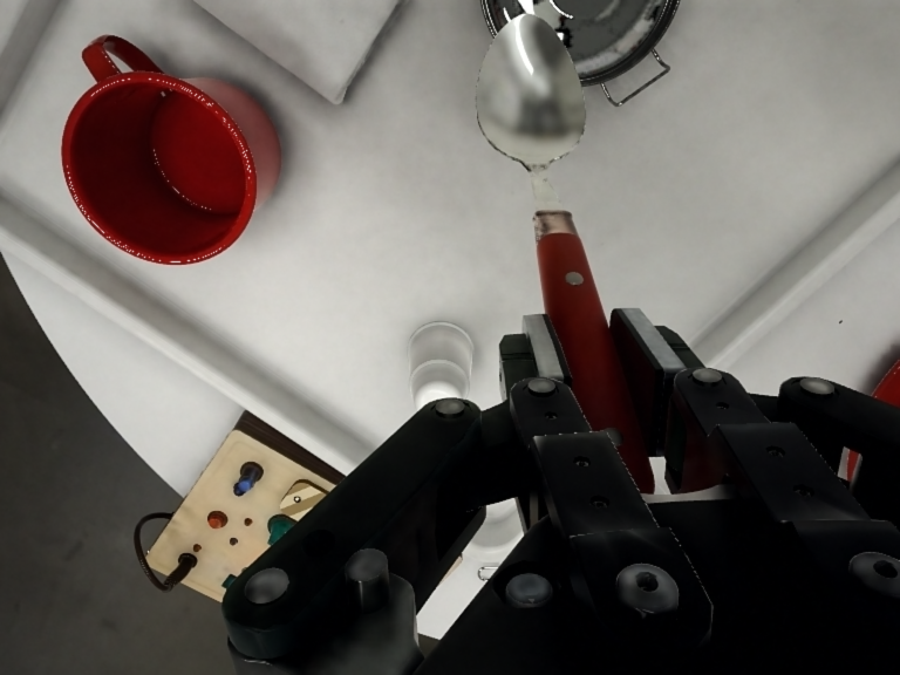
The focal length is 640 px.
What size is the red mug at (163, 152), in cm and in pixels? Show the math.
Real size ≈ 9.3 cm
Edges: (123, 250), (195, 78)
Size in pixels = √((195 - 123)² + (250 - 78)²) = 186 px
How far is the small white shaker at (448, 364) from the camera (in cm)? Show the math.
Real size ≈ 4.0 cm
Edges: (409, 366), (472, 364)
Size in pixels = √((472 - 409)² + (366 - 364)²) = 63 px
Depth = focal length · real size / size in pixels = 640 · 4.0 / 63 = 40.6 cm
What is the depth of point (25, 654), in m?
1.613
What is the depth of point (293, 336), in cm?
42.8
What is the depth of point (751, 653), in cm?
7.2
